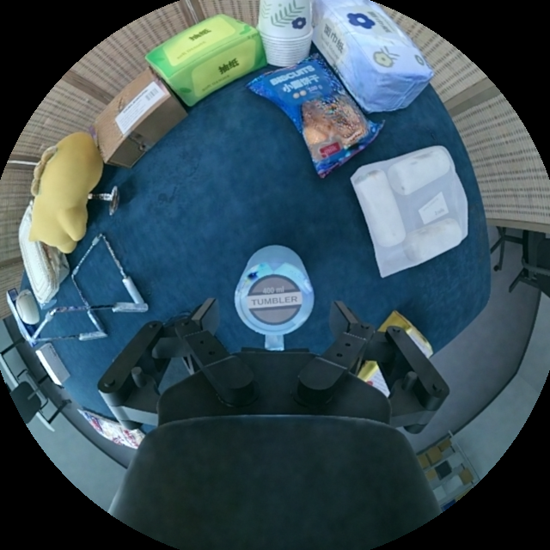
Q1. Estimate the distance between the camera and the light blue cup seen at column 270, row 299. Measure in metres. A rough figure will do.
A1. 0.16

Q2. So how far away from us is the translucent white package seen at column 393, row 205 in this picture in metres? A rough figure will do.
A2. 0.19

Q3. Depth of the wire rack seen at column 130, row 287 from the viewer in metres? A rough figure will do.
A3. 0.25

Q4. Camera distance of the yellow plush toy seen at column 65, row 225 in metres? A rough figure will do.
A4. 0.17

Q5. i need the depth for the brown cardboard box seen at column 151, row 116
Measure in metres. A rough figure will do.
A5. 0.16

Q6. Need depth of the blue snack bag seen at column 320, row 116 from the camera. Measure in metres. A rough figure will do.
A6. 0.17

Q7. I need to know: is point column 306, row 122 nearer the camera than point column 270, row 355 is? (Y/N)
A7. N

